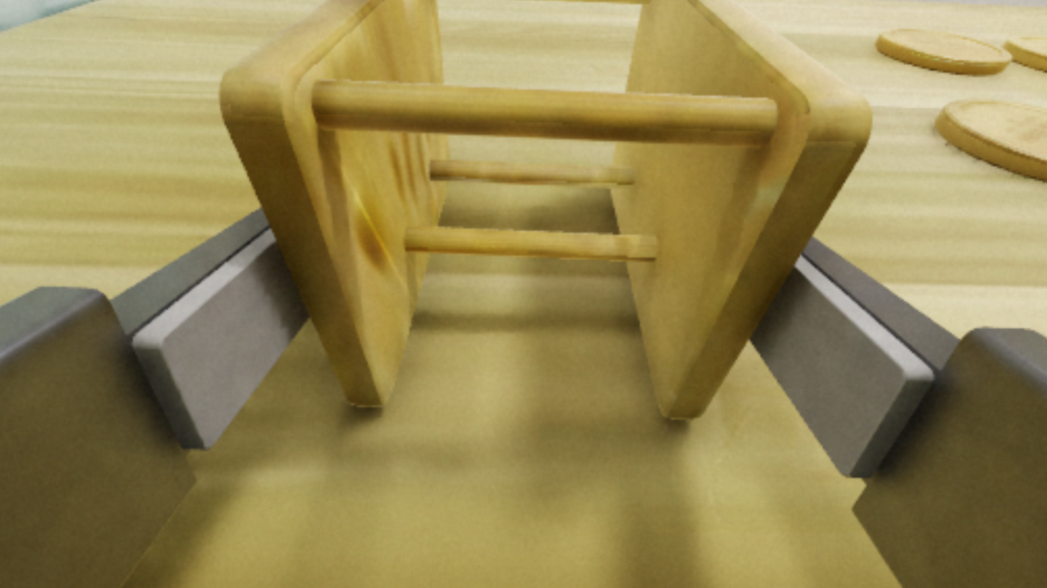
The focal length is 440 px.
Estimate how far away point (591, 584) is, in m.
0.077
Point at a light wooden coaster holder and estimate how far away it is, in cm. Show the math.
Pixel: (746, 119)
Edges: (245, 171), (836, 195)
Size in the image = √((836 − 245)² + (195 − 171)²) = 591 px
True size ≈ 7.5 cm
Depth = focal length × true size / size in the image = 440 × 7.5 / 591 = 5.6 cm
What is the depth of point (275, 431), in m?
0.094
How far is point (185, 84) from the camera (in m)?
0.227
